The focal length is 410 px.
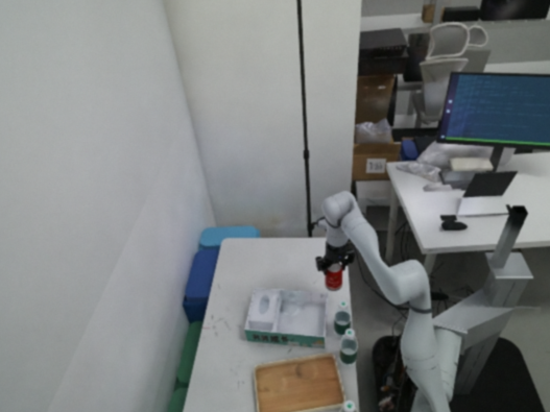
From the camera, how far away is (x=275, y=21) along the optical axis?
1.681 meters

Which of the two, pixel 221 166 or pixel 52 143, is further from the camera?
pixel 221 166

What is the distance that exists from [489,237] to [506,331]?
30.97 inches

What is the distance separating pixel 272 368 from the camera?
1.484 m

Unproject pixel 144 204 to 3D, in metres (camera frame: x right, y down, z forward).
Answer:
(-0.462, -0.004, 1.463)

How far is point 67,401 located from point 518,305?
7.145 ft

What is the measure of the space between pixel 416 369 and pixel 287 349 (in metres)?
0.612

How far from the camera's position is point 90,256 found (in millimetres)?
1116

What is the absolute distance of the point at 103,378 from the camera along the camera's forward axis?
117.9cm

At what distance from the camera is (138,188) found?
55.65 inches

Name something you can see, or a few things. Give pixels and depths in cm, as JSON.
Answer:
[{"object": "wooden tray", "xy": [281, 391], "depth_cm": 142.0}, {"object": "white box", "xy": [284, 320], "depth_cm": 163.1}, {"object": "red drink can", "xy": [336, 279], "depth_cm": 151.2}]

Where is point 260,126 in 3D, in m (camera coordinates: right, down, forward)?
(-0.071, -0.391, 2.015)

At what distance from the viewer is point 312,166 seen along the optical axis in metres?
2.159

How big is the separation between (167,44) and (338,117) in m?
0.831

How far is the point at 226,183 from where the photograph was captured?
2.264 meters

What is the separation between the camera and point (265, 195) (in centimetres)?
231.0

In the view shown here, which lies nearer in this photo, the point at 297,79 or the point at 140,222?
the point at 140,222

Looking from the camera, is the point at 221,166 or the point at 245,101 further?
the point at 221,166
